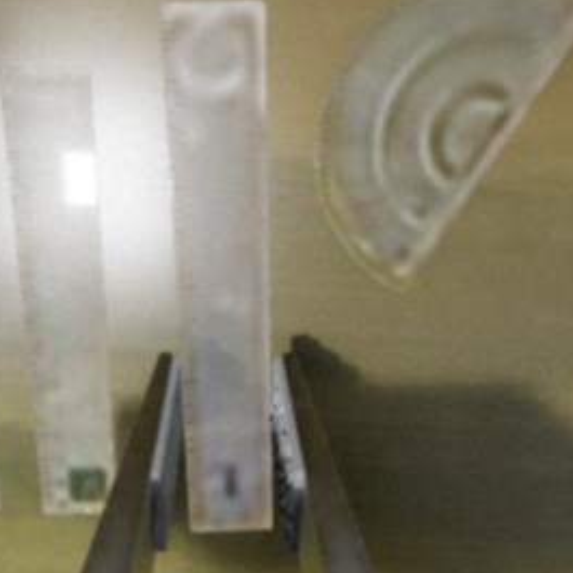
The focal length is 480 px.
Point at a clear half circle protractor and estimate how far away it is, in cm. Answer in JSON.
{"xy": [375, 174], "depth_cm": 15.7}
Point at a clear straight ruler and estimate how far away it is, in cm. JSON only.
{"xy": [57, 187], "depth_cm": 15.8}
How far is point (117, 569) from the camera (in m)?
0.081
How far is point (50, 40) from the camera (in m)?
0.149
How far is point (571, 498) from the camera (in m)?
0.191
